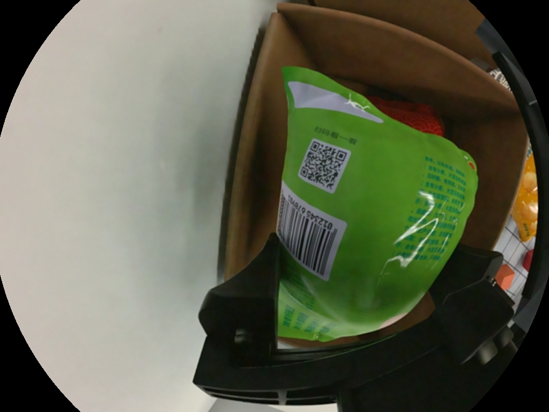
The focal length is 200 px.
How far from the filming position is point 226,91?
0.390 feet

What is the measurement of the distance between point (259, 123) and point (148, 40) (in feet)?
0.31

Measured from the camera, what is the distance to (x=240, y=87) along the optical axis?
0.428ft

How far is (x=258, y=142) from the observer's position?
142mm

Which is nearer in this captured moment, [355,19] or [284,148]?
[355,19]

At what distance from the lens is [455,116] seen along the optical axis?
0.472 ft

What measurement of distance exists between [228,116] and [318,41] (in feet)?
0.34

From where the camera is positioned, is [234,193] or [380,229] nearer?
[380,229]

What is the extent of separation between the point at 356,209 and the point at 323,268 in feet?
0.10

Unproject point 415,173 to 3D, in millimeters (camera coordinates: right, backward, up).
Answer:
(56, -63, 13)

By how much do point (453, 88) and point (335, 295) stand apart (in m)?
0.19

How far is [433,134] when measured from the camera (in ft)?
0.25

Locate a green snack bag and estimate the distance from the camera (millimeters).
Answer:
(351, 218), 68 millimeters

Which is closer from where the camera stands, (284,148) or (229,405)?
(284,148)

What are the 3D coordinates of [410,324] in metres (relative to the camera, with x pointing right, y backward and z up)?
(0.149, -0.149, -0.130)

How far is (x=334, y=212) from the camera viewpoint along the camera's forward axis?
0.233 feet

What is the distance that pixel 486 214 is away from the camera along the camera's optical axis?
93 millimetres

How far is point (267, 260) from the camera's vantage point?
8.2cm
